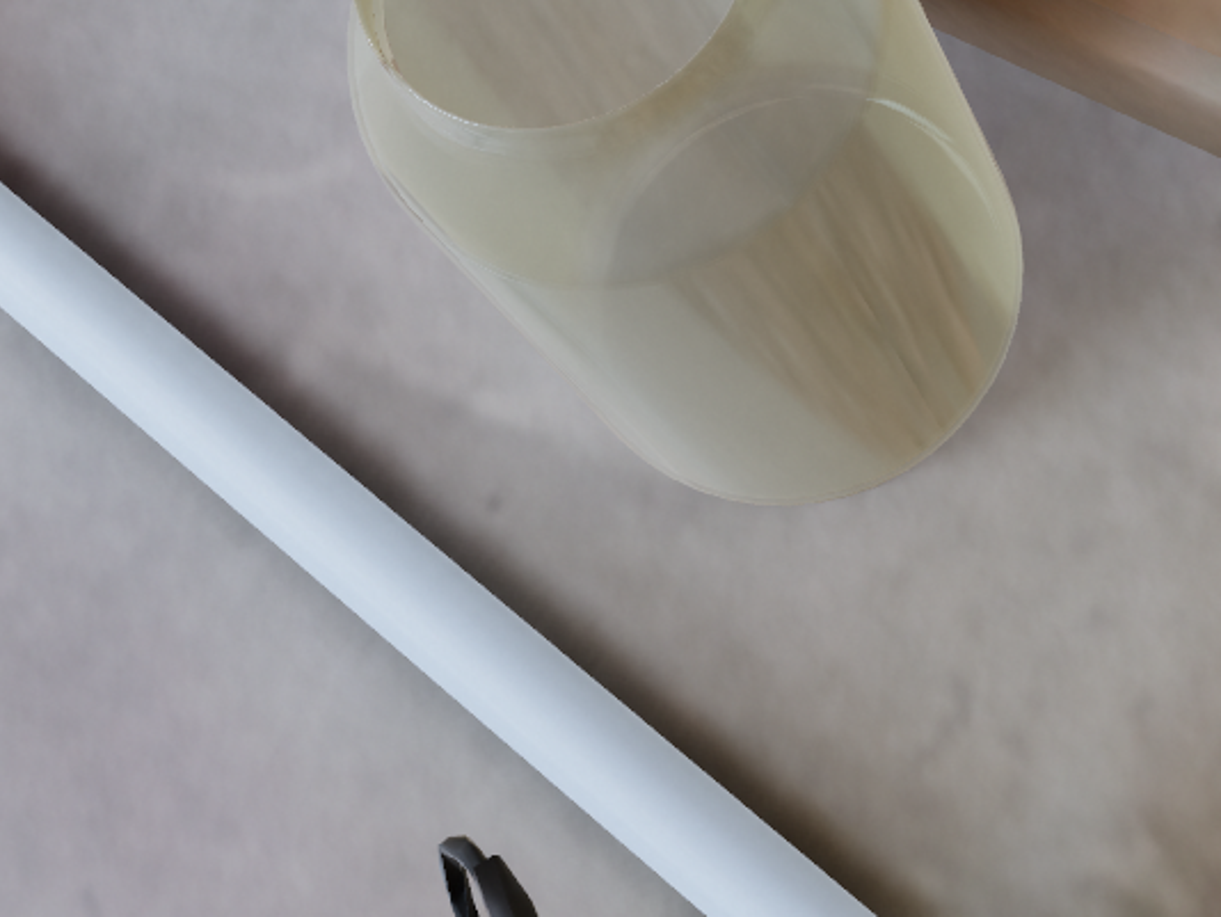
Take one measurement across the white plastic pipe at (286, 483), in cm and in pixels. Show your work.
Actual size ≈ 2.6 cm
Opposite edges: (253, 523), (316, 448)
Size in the image = √((316 − 253)² + (523 − 448)²) = 98 px
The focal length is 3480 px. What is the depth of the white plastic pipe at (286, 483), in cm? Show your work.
Distance = focal length × actual size / size in the image = 3480 × 2.6 / 98 = 92.3 cm
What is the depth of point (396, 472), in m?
0.948
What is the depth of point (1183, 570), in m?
0.874
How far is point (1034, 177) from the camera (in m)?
0.922
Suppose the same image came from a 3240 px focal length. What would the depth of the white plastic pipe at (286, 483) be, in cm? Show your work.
Distance = focal length × actual size / size in the image = 3240 × 2.6 / 98 = 86.0 cm
